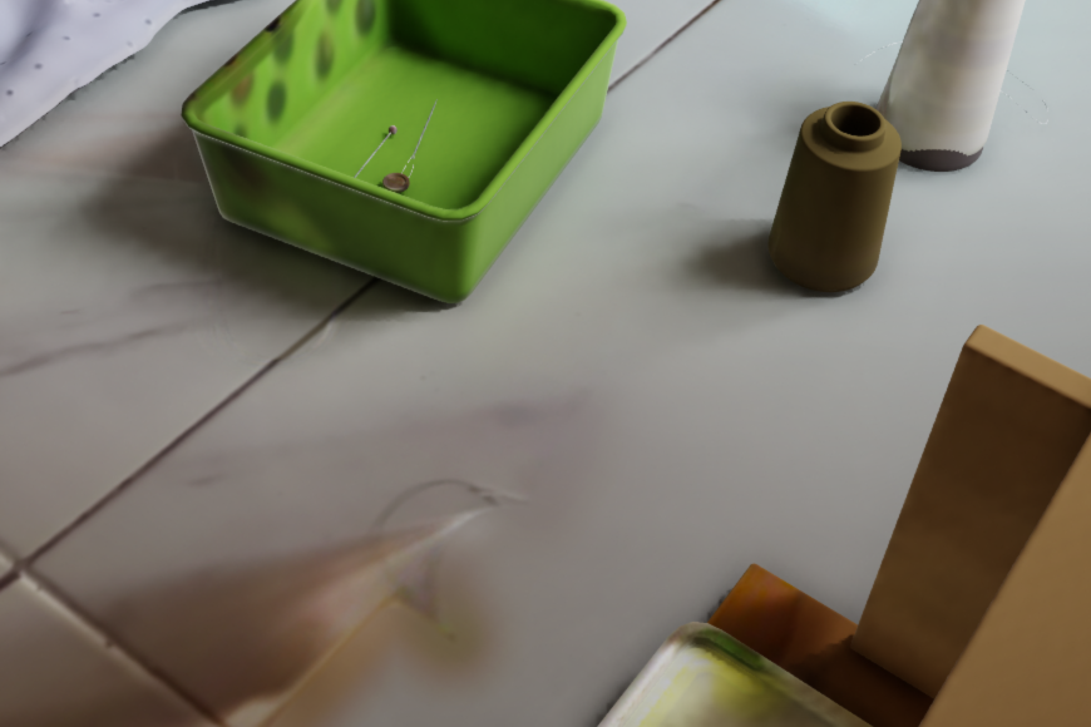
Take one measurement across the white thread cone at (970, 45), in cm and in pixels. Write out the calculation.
Real size ≈ 4.3 cm
Opposite edges: (908, 26), (1009, 57)
Size in pixels = √((1009 - 908)² + (57 - 26)²) = 106 px
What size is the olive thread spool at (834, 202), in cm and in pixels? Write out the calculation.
Real size ≈ 7.5 cm
Opposite edges: (813, 289), (860, 102)
Size in pixels = √((860 - 813)² + (289 - 102)²) = 193 px
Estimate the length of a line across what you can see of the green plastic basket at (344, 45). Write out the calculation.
Real size ≈ 13.3 cm
Opposite edges: (244, 45), (565, 167)
Size in pixels = √((565 - 244)² + (167 - 45)²) = 343 px
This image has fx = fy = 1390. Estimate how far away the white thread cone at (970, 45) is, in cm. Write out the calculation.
Distance from the camera = focal length × real size / size in pixels = 1390 × 4.3 / 106 = 56.4 cm
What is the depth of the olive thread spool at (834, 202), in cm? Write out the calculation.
Distance from the camera = focal length × real size / size in pixels = 1390 × 7.5 / 193 = 54.0 cm
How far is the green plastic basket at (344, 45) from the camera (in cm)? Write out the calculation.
Distance from the camera = focal length × real size / size in pixels = 1390 × 13.3 / 343 = 53.9 cm
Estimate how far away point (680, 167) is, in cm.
59.3
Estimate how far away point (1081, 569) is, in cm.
27.0
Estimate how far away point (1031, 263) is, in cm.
57.0
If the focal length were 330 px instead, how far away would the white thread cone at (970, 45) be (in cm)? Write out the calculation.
Distance from the camera = focal length × real size / size in pixels = 330 × 4.3 / 106 = 13.4 cm
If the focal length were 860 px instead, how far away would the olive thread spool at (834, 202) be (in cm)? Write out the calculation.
Distance from the camera = focal length × real size / size in pixels = 860 × 7.5 / 193 = 33.4 cm
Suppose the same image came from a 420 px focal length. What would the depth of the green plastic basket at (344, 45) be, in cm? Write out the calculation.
Distance from the camera = focal length × real size / size in pixels = 420 × 13.3 / 343 = 16.3 cm
